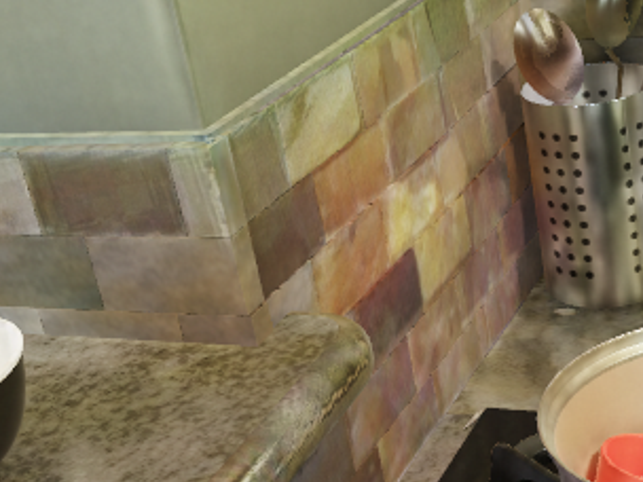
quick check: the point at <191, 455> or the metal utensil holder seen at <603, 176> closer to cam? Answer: the point at <191, 455>
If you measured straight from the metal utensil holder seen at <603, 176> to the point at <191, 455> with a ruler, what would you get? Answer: 50.5 cm
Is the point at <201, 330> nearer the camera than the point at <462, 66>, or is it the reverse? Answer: the point at <201, 330>
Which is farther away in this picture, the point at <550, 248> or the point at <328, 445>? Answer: the point at <550, 248>
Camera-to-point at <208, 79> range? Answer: 71.5 cm
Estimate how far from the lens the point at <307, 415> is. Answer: 67.3 cm
